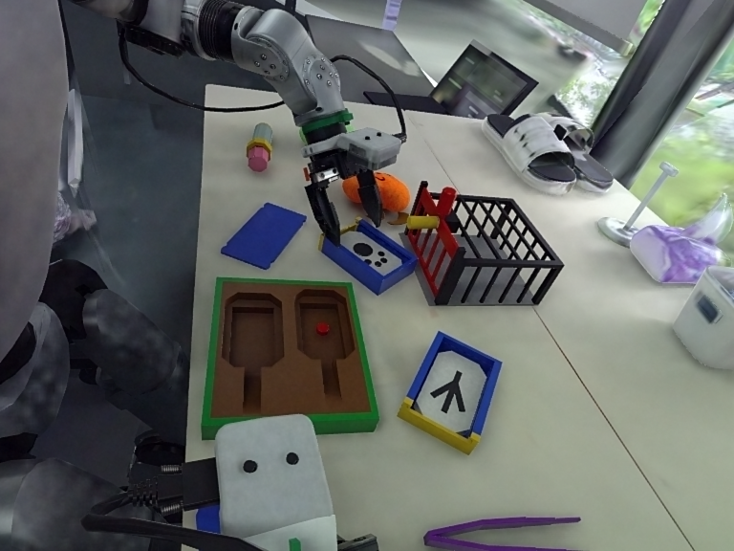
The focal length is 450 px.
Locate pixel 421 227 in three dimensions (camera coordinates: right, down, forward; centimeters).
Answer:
(6.3, -5.5, 52.2)

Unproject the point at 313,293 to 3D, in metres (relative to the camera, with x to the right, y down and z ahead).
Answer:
(-0.056, 0.019, 0.477)

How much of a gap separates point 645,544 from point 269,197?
0.55 metres

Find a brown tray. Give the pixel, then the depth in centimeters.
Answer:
[280,338], 43.0 centimeters

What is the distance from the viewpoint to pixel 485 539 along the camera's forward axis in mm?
345

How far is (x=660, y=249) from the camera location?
0.66 meters

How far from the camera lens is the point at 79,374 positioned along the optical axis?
3.871ft

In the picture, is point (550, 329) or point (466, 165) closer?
point (550, 329)

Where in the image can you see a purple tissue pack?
[662, 263]

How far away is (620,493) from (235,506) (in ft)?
1.18

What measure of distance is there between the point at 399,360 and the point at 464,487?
0.431ft

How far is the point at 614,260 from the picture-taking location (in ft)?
2.27

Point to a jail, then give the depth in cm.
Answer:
(445, 277), 50.2 cm

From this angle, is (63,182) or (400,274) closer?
(400,274)

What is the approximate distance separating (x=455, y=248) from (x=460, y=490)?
9.28 inches

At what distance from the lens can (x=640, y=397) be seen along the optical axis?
490 mm

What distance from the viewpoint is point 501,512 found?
0.36 metres

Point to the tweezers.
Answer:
(441, 539)

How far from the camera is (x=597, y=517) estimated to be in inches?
14.86

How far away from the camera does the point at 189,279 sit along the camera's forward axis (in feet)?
5.18

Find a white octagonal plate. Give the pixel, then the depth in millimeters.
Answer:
(460,381), 436 millimeters

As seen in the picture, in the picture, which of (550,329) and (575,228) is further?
(575,228)
